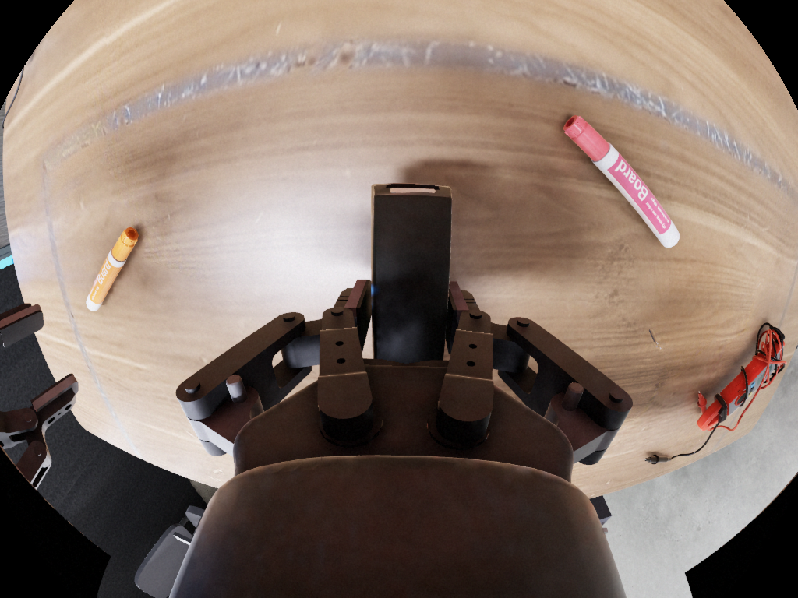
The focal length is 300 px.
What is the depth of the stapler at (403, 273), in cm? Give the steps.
True span: about 3.0 cm
Endpoints: (370, 273), (449, 273)
Apparent span = 449 - 370 = 79 px
Depth = focal length * true span / apparent span = 300 * 3.0 / 79 = 11.4 cm
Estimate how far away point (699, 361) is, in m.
0.221
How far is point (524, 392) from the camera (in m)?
0.103
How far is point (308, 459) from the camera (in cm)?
3.3
